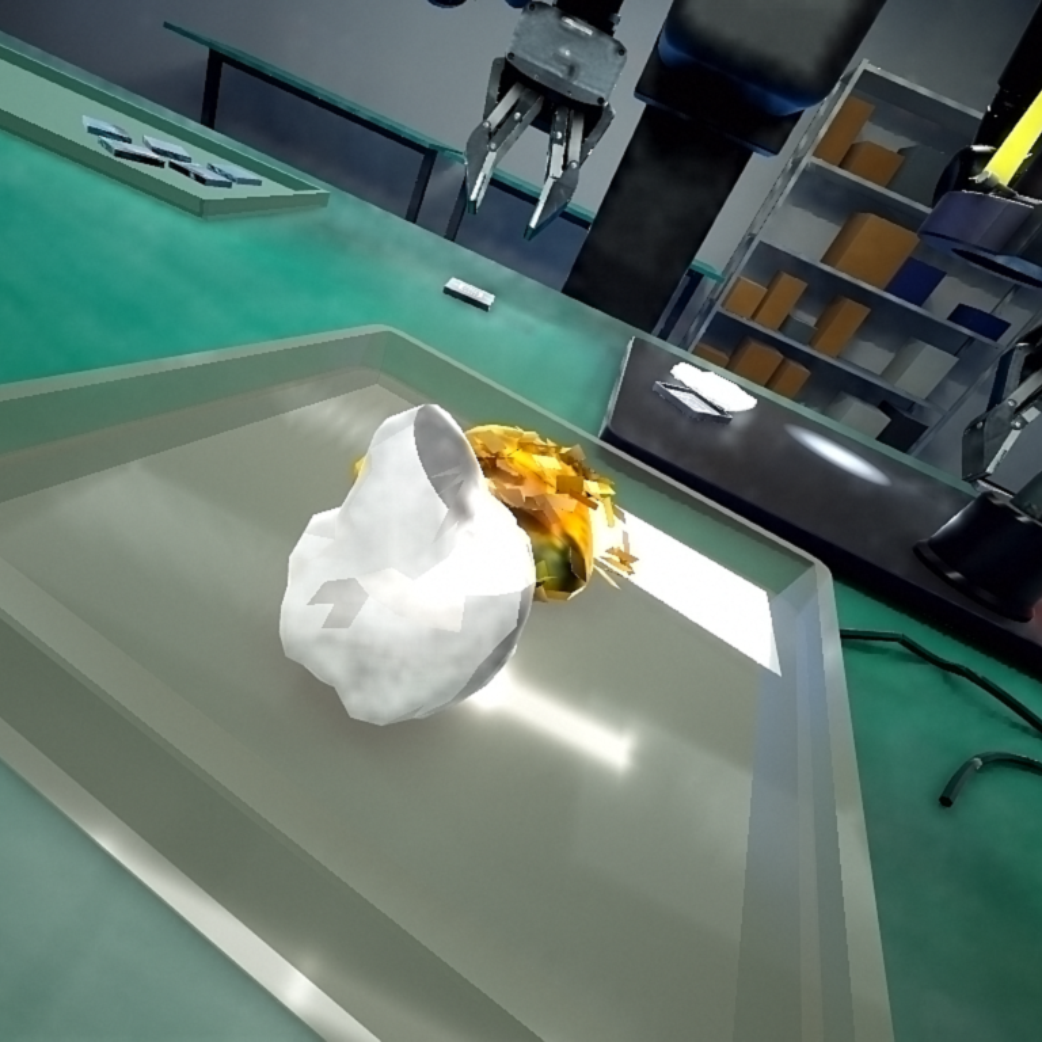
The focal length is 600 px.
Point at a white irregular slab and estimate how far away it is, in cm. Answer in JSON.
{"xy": [719, 390], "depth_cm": 41.1}
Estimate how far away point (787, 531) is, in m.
0.27
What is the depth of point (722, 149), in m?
0.76
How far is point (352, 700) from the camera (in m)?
0.11
